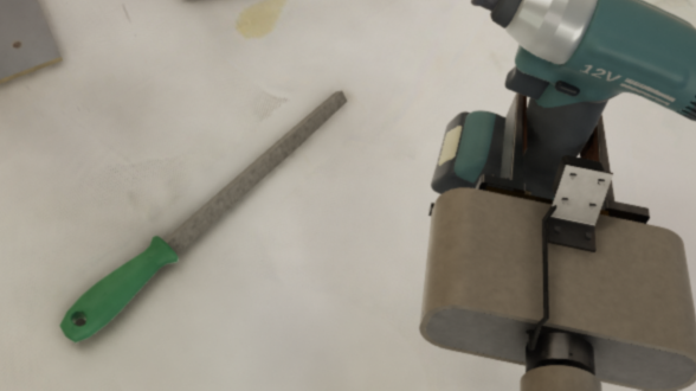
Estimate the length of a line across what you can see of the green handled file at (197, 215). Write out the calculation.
Real size ≈ 30.5 cm
Edges: (65, 335), (337, 91)
Size in pixels = sqrt((337 - 65)^2 + (335 - 91)^2) = 365 px
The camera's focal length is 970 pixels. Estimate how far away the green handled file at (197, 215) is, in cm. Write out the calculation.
Distance from the camera = focal length * real size / size in pixels = 970 * 30.5 / 365 = 81.1 cm
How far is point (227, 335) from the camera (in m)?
0.745
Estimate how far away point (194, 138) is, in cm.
83.2
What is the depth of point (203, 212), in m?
0.779
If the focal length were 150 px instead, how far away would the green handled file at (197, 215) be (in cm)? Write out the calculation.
Distance from the camera = focal length * real size / size in pixels = 150 * 30.5 / 365 = 12.5 cm
